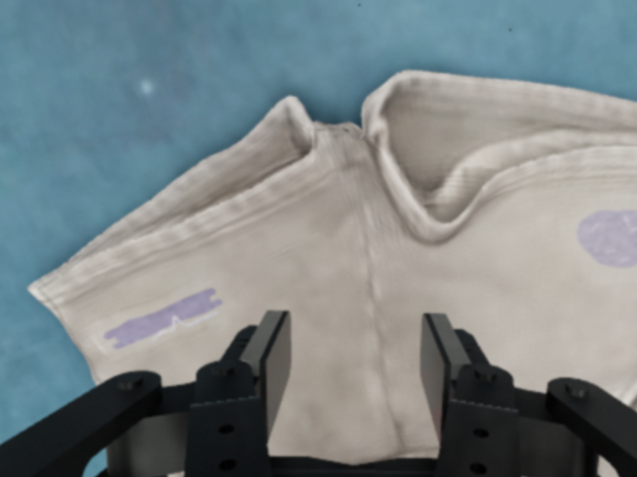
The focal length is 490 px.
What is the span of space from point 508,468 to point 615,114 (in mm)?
246

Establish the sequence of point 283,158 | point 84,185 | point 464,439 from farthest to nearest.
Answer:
point 84,185 → point 283,158 → point 464,439

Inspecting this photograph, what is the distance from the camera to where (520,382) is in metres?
0.283

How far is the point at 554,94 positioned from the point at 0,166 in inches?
12.84

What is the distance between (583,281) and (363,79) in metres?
0.169

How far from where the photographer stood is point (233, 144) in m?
0.289

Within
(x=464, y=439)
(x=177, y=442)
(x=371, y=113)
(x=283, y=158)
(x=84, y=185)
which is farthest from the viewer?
(x=84, y=185)

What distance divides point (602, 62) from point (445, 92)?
0.086 metres

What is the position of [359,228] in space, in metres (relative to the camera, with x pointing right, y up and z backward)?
(0.024, 0.006, -0.274)

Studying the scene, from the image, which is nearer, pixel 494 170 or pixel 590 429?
pixel 590 429

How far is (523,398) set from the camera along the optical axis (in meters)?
0.106

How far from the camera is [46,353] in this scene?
33.6 cm

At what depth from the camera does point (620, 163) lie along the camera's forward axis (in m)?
0.244

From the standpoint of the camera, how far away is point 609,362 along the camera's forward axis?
0.270 meters

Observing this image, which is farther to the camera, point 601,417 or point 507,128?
point 507,128

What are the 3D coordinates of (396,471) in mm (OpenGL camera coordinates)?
(13, -38, -79)

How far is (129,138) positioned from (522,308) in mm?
250

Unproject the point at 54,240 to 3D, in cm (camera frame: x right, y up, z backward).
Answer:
(-16.2, -0.1, -31.8)

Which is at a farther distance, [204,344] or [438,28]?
[204,344]

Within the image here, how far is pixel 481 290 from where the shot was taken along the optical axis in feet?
0.896

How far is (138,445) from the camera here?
104mm

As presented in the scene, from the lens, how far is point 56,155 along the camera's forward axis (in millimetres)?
306

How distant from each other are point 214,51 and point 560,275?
0.233 metres
